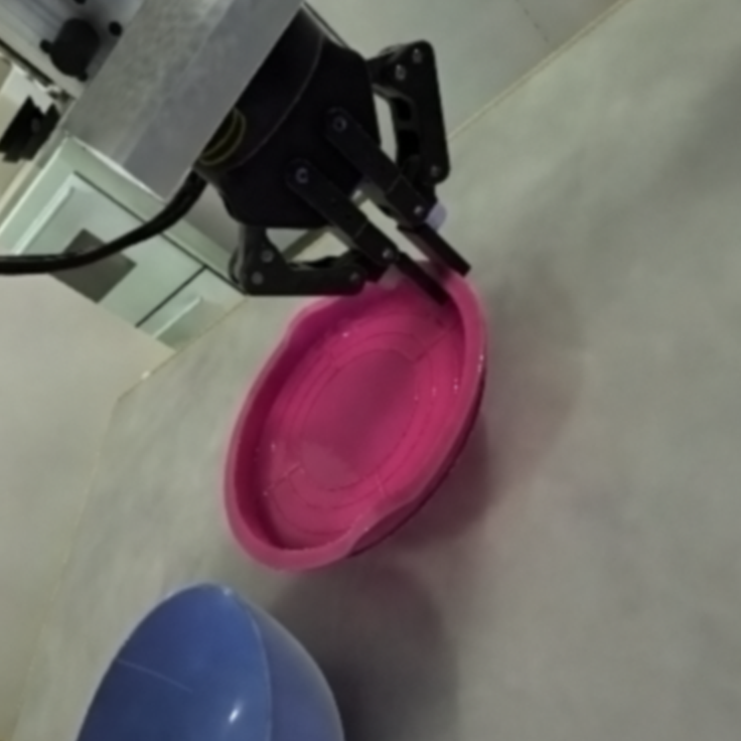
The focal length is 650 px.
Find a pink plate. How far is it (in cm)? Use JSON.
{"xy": [356, 398], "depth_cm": 34.9}
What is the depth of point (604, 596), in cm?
24.0
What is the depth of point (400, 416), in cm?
31.7
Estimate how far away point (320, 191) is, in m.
0.27
